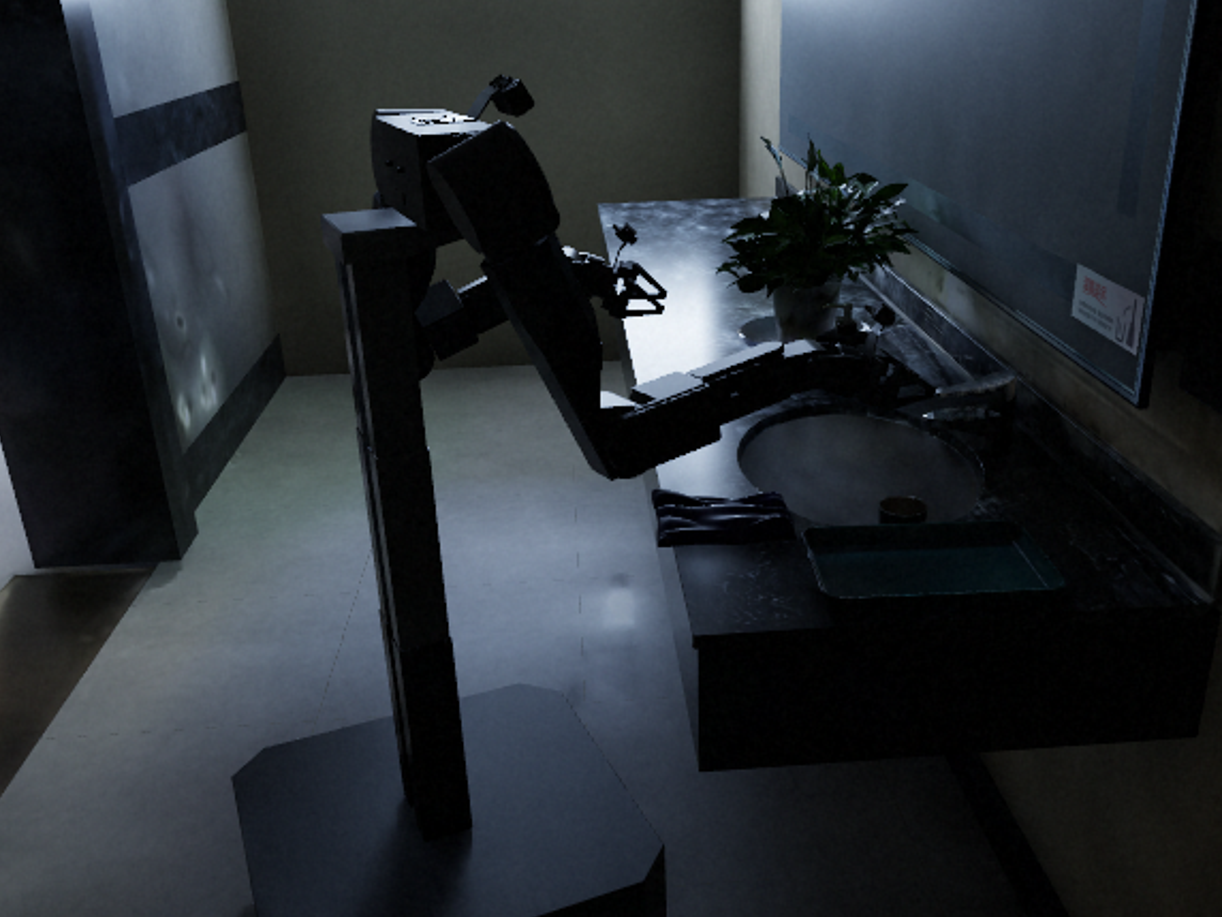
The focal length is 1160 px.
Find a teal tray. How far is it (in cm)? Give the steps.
Pixel: (938, 556)
Opposite edges: (814, 569), (1050, 560)
Size in pixels = √((1050 − 814)² + (569 − 560)²) = 236 px
Physical size ≈ 28.0 cm
Distance from the camera = focal length × physical size / size in pixels = 1160 × 28.0 / 236 = 137.6 cm
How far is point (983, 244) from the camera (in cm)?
184.8
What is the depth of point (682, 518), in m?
1.541
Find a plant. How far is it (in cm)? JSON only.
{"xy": [797, 251], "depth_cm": 214.6}
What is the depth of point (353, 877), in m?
1.767
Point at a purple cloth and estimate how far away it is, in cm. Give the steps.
Pixel: (770, 507)
Opposite edges: (655, 517), (792, 517)
Size in pixels = 792 − 655 = 137 px
Physical size ≈ 18.3 cm
Distance from the camera = focal length × physical size / size in pixels = 1160 × 18.3 / 137 = 154.9 cm
